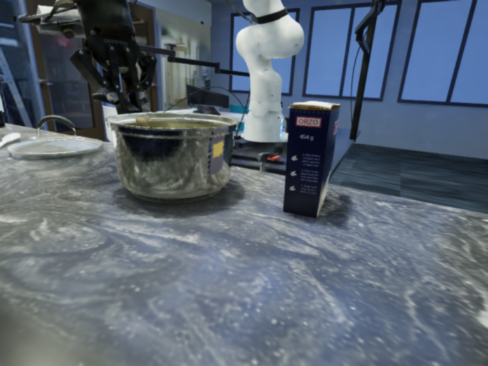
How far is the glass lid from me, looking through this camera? 537 millimetres.
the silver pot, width 150 millimetres.
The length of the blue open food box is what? 134 millimetres.
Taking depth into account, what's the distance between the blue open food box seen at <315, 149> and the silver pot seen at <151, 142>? 185 millimetres.
